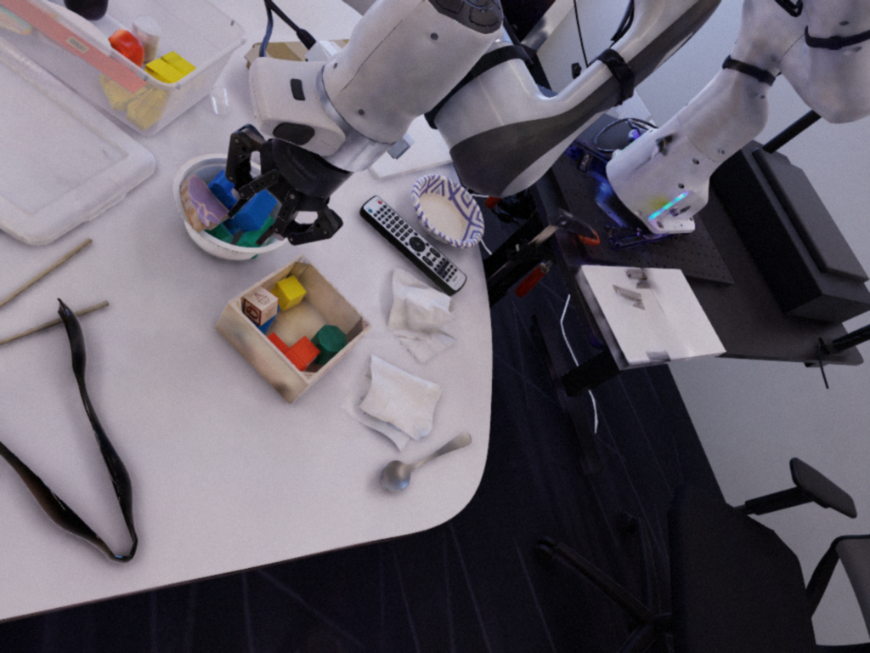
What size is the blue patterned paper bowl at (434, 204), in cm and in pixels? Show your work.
Real size ~ 14.9 cm
Edges: (413, 184), (481, 238)
Size in the image = sqrt((481 - 413)**2 + (238 - 184)**2) = 87 px
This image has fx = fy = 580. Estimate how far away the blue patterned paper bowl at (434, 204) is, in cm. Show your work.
Depth = focal length * real size / size in the image = 580 * 14.9 / 87 = 99.3 cm
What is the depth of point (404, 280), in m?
0.89
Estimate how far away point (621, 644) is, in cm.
173.1
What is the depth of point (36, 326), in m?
0.59
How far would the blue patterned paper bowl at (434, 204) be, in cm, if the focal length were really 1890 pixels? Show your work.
Depth = focal length * real size / size in the image = 1890 * 14.9 / 87 = 323.7 cm
